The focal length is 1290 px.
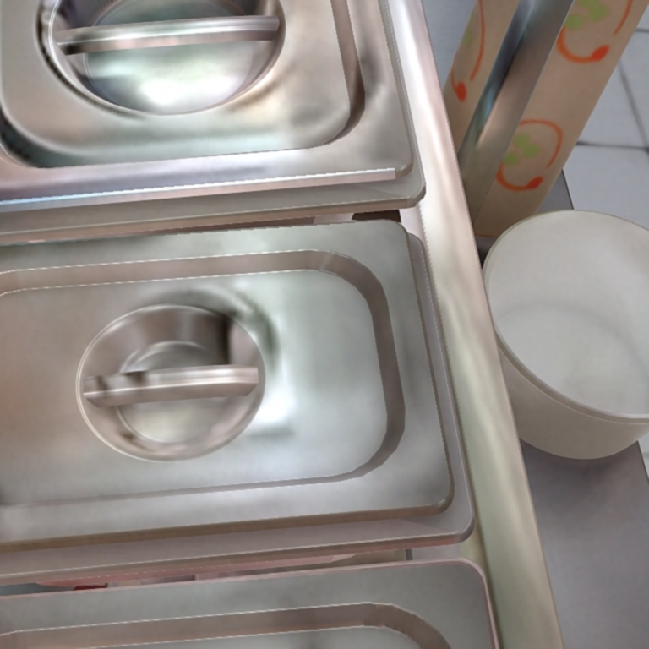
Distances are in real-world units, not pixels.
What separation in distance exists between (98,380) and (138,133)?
0.107m

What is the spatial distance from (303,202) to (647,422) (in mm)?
289

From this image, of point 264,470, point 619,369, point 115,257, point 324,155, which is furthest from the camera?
point 619,369

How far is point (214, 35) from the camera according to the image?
50.1 centimetres

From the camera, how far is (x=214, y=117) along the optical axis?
0.477m

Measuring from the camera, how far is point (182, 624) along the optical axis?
0.364m

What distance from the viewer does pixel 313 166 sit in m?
0.458

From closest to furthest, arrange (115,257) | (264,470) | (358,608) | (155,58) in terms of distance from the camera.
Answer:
(358,608) < (264,470) < (115,257) < (155,58)

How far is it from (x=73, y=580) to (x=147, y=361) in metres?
0.077

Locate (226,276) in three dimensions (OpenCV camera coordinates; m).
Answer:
(-0.033, -0.016, 0.436)

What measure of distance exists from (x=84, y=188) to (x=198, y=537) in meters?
0.135

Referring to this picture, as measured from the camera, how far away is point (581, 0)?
0.655 meters

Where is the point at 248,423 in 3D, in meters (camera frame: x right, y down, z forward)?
(-0.024, 0.031, 0.405)

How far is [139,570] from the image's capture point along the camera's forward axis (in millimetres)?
385

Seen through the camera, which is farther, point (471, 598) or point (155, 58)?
point (155, 58)

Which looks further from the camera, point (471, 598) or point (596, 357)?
point (596, 357)

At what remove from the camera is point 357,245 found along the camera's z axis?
439 millimetres

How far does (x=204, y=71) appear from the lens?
20.02 inches

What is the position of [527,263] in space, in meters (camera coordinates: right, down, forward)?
(0.120, -0.036, 0.760)

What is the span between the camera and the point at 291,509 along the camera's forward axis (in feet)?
1.254

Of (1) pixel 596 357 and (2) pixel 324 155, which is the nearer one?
(2) pixel 324 155

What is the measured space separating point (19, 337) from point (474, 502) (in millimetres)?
156

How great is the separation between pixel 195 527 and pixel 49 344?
0.084 metres
